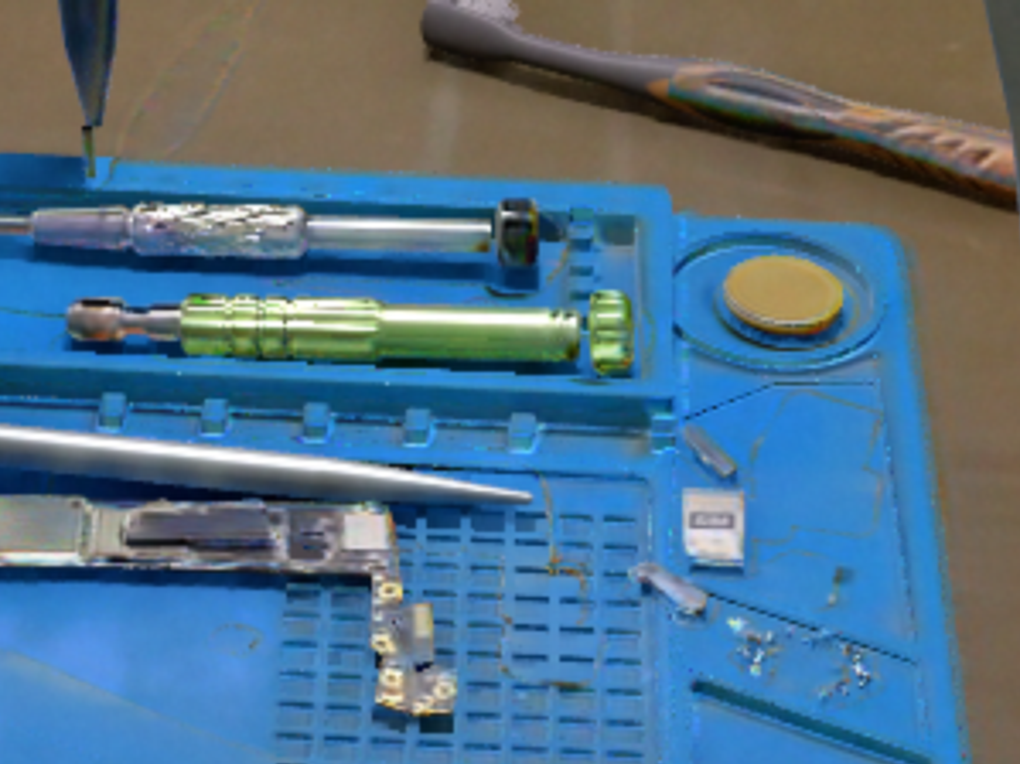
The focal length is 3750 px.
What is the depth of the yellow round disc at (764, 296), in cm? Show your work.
True size ≈ 2.3 cm
Edge pixels: (723, 296), (842, 296)
Size in pixels = 842 − 723 = 119 px
Distance = focal length × true size ÷ size in pixels = 3750 × 2.3 ÷ 119 = 72.5 cm
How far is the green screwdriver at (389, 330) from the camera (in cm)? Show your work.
True size ≈ 9.7 cm
Edge pixels: (65, 320), (579, 336)
Size in pixels = √((579 − 65)² + (336 − 320)²) = 514 px
Distance = focal length × true size ÷ size in pixels = 3750 × 9.7 ÷ 514 = 70.8 cm
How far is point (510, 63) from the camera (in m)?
0.800
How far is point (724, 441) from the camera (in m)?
0.693
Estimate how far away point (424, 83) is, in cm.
79.4
